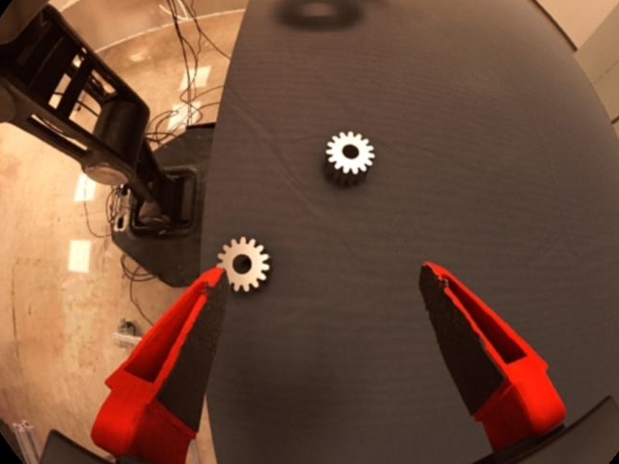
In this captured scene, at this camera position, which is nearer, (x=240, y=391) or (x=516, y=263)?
(x=240, y=391)

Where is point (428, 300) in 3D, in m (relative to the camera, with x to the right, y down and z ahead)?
(0.045, 0.026, 0.089)

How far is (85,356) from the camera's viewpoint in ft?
3.188

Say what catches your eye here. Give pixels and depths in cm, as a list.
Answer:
- metal gear (251, 251): 19.5 cm

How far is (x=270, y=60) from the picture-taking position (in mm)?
272

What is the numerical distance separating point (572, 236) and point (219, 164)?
0.452 m

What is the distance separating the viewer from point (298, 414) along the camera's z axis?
0.621 feet

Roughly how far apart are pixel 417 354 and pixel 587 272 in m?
0.303

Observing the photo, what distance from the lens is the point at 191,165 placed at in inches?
34.15

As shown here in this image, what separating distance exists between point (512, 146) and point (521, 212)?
0.091 m

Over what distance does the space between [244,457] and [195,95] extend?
1657mm

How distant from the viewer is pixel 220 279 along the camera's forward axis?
9.0 centimetres

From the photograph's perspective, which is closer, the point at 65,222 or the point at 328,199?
the point at 328,199

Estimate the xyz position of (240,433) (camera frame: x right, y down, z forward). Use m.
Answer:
(-0.064, 0.184, 0.183)

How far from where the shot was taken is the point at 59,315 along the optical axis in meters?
1.011

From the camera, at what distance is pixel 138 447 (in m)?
0.031

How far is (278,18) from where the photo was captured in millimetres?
295

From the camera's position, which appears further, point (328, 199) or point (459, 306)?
point (328, 199)
